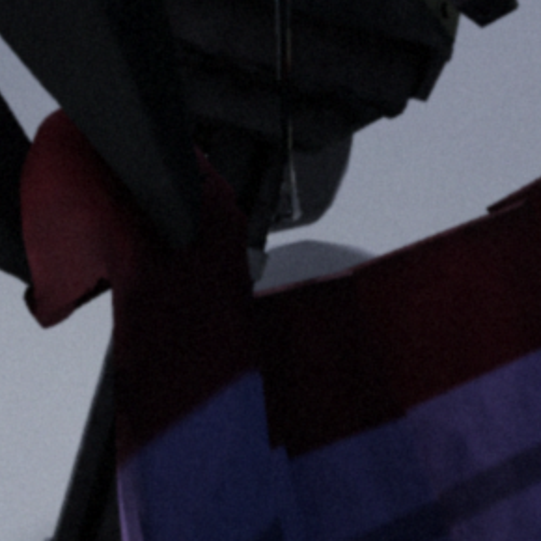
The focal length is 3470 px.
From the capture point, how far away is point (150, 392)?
429 millimetres

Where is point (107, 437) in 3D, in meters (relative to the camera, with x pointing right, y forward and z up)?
(-0.054, 1.153, -0.055)

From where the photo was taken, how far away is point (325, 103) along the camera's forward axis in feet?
3.745

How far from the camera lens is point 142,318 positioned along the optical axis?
423 mm

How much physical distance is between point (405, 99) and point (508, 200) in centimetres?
42.2

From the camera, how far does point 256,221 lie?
115.0 centimetres

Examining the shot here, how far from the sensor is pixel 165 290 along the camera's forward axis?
429 mm

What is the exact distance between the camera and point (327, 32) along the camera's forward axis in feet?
3.552

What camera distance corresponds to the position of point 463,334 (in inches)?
24.80

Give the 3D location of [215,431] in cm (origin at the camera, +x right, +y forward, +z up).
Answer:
(-0.7, 45.1, -2.1)

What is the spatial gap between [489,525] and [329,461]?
5.6 cm

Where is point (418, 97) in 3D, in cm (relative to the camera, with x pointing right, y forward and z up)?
(4.7, 109.2, 5.4)

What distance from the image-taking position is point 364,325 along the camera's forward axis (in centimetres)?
60.2

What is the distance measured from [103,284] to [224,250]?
21 millimetres

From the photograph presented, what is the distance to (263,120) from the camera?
114.2cm
